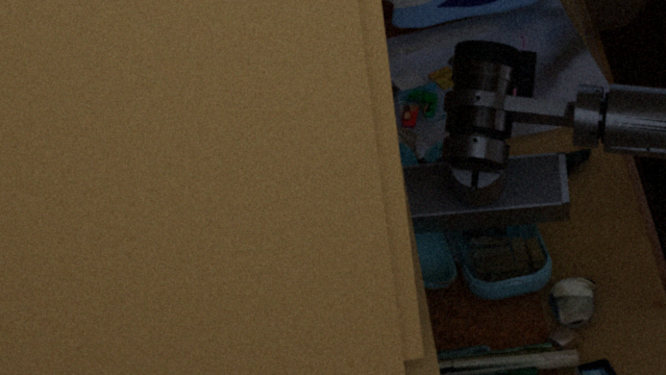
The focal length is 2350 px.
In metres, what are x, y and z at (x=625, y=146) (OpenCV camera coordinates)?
(0.220, -0.031, 1.772)

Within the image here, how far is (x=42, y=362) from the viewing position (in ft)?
4.088

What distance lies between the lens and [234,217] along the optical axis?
1.199 m

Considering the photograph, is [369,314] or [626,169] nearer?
[369,314]

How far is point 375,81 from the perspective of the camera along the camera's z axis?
1181mm

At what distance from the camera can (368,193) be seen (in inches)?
47.14

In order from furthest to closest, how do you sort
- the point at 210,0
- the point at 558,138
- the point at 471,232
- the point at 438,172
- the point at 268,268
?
the point at 558,138 → the point at 471,232 → the point at 438,172 → the point at 268,268 → the point at 210,0

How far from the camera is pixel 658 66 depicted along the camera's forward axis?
359.7 centimetres

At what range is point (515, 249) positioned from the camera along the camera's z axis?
207.1 cm

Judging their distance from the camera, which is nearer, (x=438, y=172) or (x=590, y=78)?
(x=438, y=172)

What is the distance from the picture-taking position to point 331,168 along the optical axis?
3.891 feet

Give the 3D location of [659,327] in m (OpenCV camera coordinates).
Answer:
(0.278, 0.119, 2.001)

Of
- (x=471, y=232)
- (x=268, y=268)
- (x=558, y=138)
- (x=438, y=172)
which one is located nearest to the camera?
(x=268, y=268)

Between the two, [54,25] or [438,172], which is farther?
[438,172]

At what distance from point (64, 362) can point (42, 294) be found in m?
0.047

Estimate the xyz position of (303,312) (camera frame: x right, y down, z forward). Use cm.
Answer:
(-1.6, 6.6, 124.0)

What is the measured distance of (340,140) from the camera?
1.176 m

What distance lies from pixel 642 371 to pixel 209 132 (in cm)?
87.3

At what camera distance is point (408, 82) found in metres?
2.320

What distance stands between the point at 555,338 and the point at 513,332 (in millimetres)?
43

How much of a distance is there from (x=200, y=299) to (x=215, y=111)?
4.71 inches

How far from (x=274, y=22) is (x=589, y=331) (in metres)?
0.932

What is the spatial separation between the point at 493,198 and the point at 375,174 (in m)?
0.708
